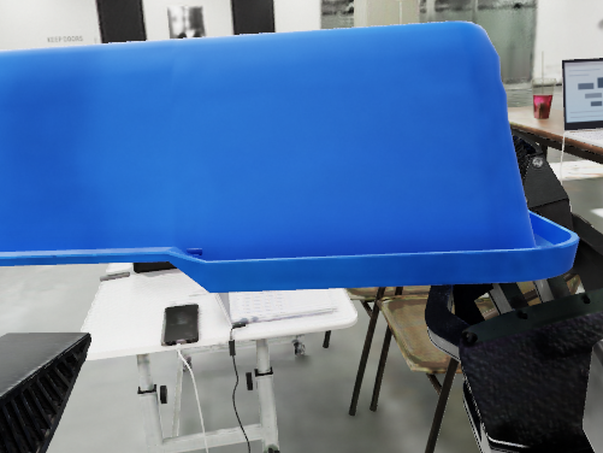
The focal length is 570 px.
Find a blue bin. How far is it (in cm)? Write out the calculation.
Location: (277, 204)
Edge pixels: (204, 37), (213, 292)
Span in pixels = √((213 - 204)² + (292 - 37)²) = 255 px
True span ≈ 8.2 cm
Depth = focal length · true span / span in pixels = 570 · 8.2 / 255 = 18.3 cm
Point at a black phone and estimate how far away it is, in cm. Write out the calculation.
Location: (173, 334)
Edge pixels: (162, 325), (198, 325)
Span in pixels = 198 - 162 = 36 px
True span ≈ 7.7 cm
Depth = focal length · true span / span in pixels = 570 · 7.7 / 36 = 121.9 cm
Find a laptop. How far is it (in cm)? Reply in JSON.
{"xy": [587, 101], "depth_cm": 175.8}
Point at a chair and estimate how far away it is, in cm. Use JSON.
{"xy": [415, 334], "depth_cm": 168.5}
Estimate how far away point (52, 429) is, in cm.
14.5
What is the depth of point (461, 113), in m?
0.176
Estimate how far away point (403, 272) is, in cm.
16.4
